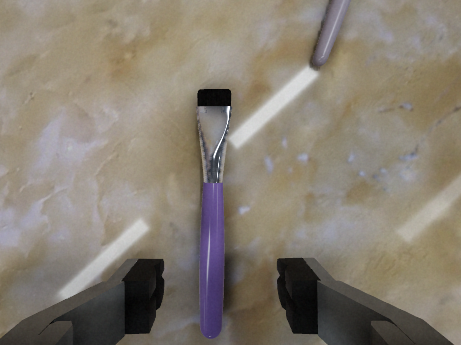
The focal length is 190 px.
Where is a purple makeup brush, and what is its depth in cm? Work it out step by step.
Pixel: (212, 290)
Edges: (214, 89), (214, 337)
Size in pixels = 337 − 89 = 248 px
Real size ≈ 13.8 cm
Distance = focal length × real size / size in pixels = 190 × 13.8 / 248 = 10.6 cm
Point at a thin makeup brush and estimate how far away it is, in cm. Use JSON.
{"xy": [336, 5], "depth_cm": 11.0}
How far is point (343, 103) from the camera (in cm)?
11.8
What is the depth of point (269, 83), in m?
0.119
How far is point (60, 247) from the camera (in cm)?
12.0
